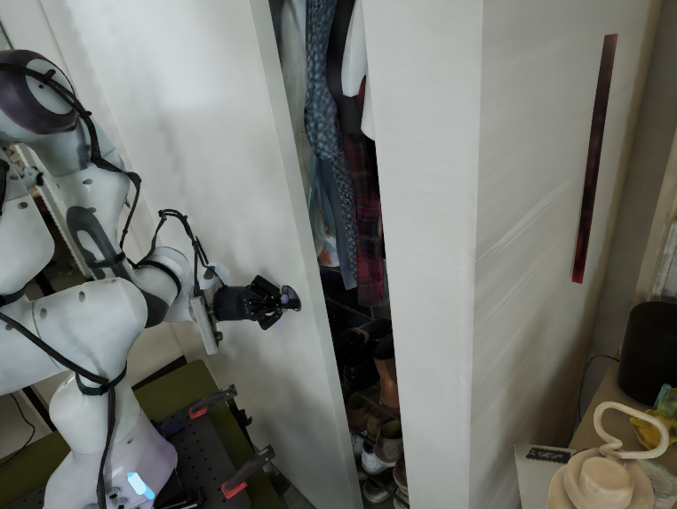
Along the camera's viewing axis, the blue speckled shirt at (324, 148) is 31 inches out.
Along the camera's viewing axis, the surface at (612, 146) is 30 inches out.
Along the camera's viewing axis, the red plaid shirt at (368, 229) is 35 inches out.
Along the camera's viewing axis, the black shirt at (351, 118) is 30 inches out.
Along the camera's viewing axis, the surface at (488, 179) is 16 inches out.
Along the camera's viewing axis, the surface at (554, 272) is 27 inches out.
